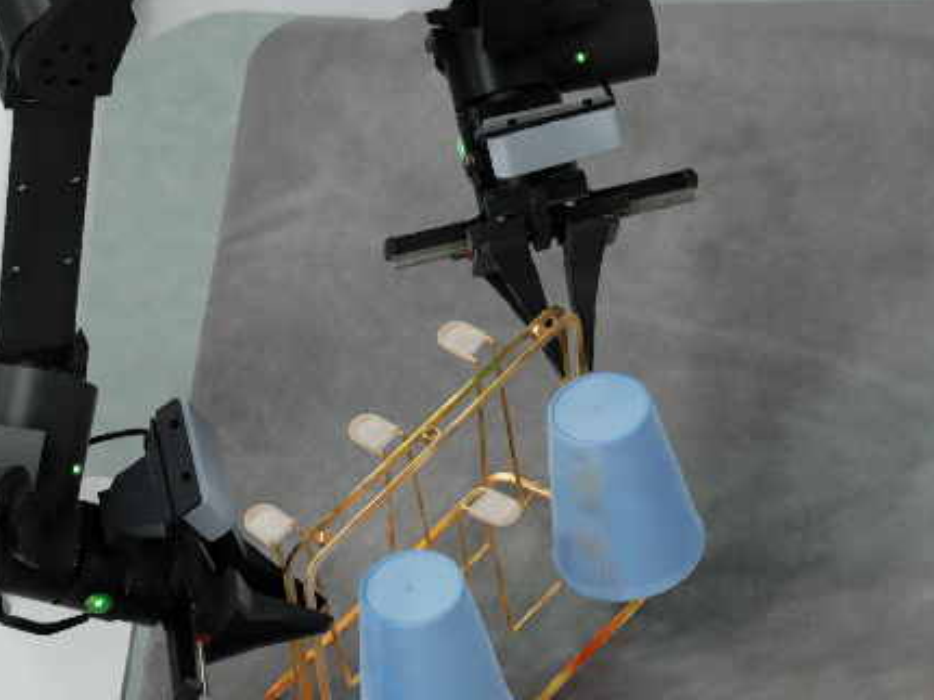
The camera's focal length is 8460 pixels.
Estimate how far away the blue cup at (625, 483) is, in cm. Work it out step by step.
Real size ~ 12.6 cm
Endpoints: (620, 373), (631, 599)
Size in pixels = sqrt((631 - 620)**2 + (599 - 373)**2) = 226 px
Depth = focal length * real size / size in pixels = 8460 * 12.6 / 226 = 471.7 cm
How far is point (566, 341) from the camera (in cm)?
459.1
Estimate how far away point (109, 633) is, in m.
4.70
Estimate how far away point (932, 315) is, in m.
4.78
